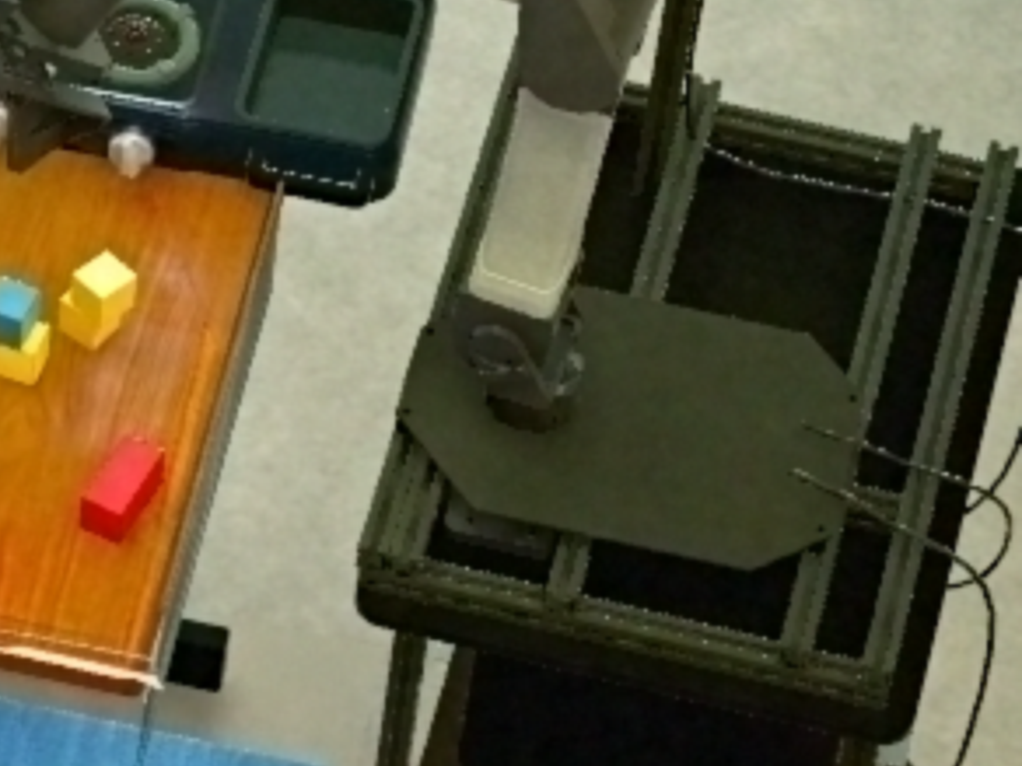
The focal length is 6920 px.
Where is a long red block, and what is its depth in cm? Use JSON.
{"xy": [127, 459], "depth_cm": 433.0}
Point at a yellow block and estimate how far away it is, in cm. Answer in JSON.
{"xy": [19, 369], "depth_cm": 439.7}
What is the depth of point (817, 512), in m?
4.321
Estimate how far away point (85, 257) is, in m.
4.476
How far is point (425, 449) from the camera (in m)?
4.348
